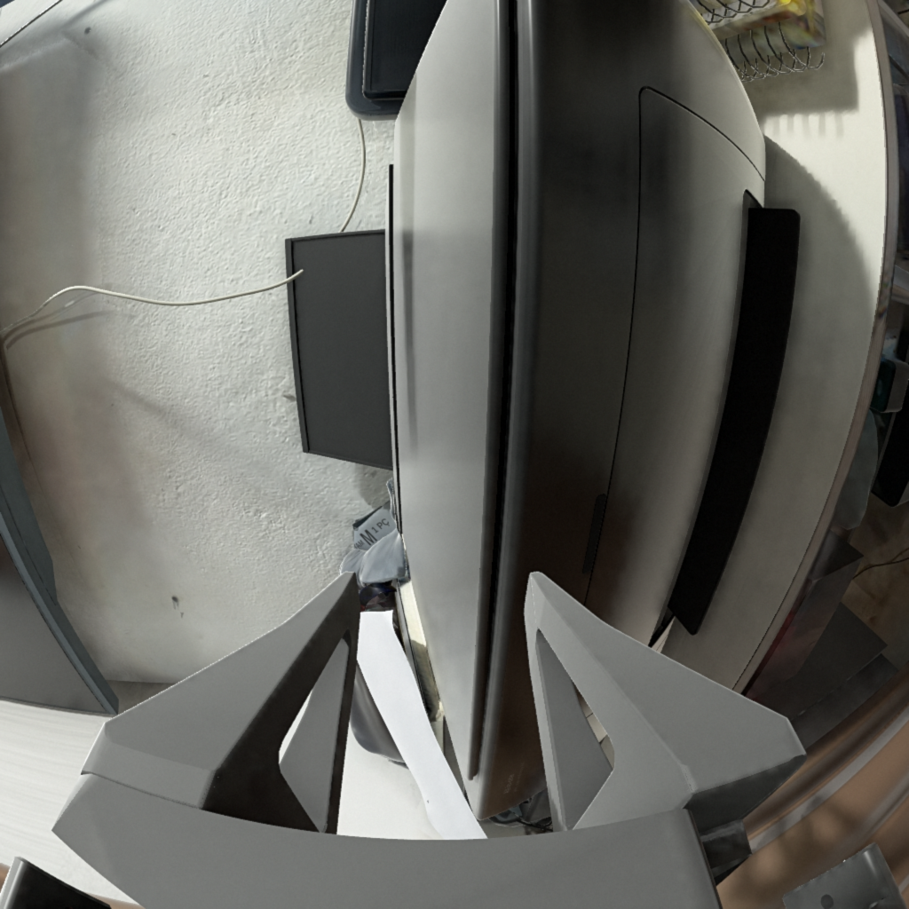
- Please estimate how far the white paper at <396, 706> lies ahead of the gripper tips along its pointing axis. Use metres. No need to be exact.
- Approx. 0.17 m
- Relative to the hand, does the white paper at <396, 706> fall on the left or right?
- Left
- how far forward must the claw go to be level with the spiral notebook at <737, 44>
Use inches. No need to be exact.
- Approx. 4 in
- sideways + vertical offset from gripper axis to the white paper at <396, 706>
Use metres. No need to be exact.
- Left: 0.05 m and down: 0.30 m
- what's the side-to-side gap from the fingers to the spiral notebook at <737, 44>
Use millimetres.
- Right: 136 mm
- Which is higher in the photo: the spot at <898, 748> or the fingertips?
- The fingertips
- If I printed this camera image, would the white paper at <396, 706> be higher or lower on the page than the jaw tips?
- Lower
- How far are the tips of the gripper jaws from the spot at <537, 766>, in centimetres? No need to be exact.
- Approx. 17 cm
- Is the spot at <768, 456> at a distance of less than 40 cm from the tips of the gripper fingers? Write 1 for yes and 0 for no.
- 1
